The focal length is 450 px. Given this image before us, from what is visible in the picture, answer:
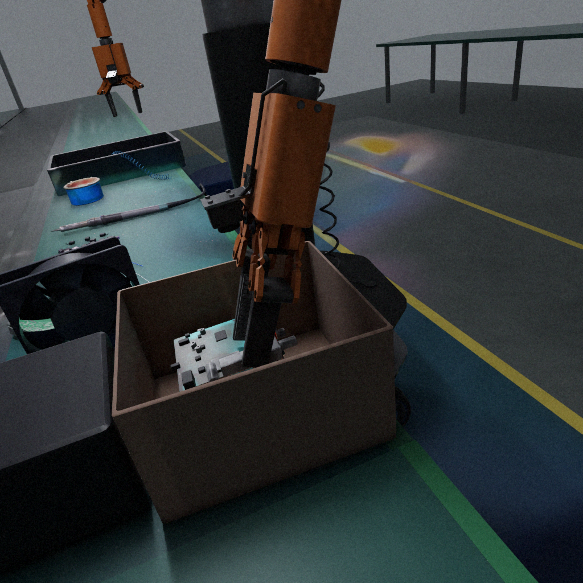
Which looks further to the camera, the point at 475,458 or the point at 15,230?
the point at 475,458

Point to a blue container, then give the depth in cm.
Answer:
(87,189), 112.1 cm

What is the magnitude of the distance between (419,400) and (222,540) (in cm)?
106.9

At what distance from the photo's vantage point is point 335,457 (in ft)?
1.210

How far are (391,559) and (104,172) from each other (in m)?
1.237

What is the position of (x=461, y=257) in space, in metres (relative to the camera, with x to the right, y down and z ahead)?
(0.749, -0.149, 1.987)

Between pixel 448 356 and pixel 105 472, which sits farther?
pixel 448 356

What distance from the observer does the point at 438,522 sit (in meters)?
0.315

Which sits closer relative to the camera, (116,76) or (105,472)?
(105,472)

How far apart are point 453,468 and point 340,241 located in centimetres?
140.5

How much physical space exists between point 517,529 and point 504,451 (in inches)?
8.06

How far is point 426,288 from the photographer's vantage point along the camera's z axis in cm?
180.7

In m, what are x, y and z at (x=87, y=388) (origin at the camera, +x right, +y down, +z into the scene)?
(-0.158, 0.075, 0.350)

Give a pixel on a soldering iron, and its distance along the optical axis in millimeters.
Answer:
(115, 218), 967 millimeters

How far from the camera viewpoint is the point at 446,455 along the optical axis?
3.701 feet

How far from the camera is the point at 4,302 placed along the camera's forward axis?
447 mm

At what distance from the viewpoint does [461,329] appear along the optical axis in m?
1.553

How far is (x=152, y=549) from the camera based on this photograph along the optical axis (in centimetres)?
32.7

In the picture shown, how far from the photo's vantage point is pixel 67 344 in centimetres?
40.8
